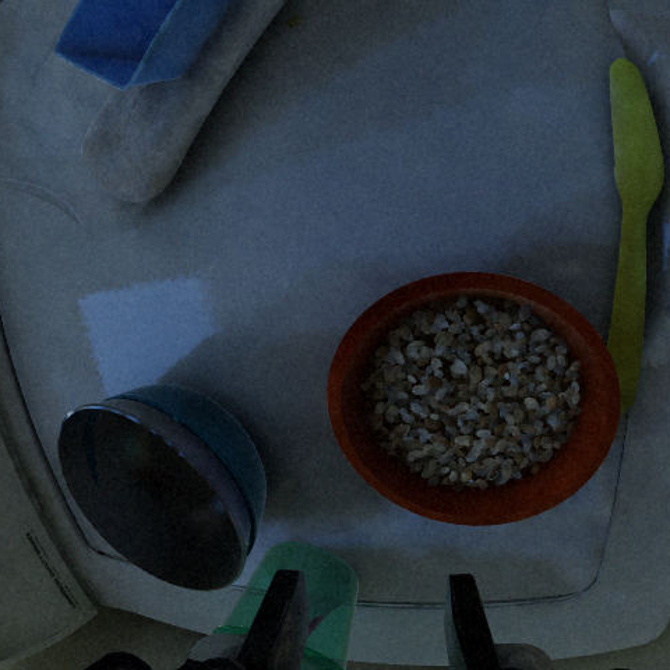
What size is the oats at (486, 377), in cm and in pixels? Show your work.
Real span ~ 8.9 cm
Edges: (400, 463), (544, 320)
Span in pixels = sqrt((544 - 400)**2 + (463 - 320)**2) = 203 px
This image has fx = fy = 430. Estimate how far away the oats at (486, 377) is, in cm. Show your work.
Depth = focal length * real span / span in pixels = 430 * 8.9 / 203 = 18.9 cm
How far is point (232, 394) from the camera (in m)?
0.215
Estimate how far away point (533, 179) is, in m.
0.172
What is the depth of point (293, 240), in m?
0.188
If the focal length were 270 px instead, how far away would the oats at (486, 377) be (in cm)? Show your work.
Depth = focal length * real span / span in pixels = 270 * 8.9 / 203 = 11.8 cm
